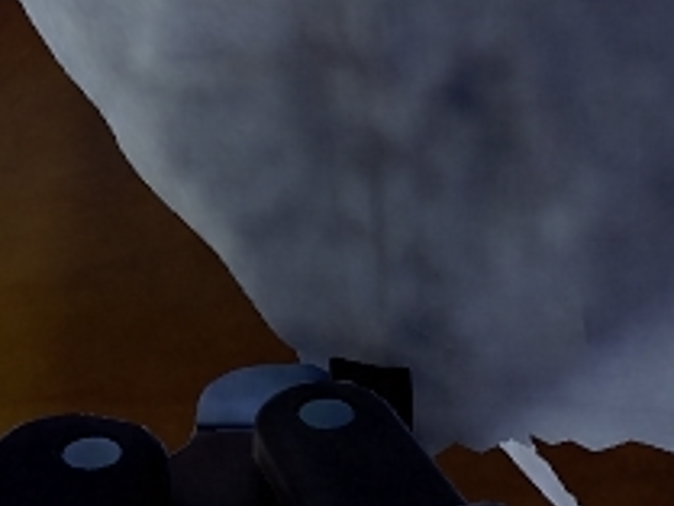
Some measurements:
| further back: pixel (307, 169) or pixel (17, 501) | Pixel (307, 169). |
| camera range to pixel (295, 98) | 13 centimeters. |
| depth at pixel (185, 359) | 51 centimeters. |
| pixel (478, 317) depth value | 13 centimeters. |
| camera depth of pixel (472, 217) | 13 centimeters. |
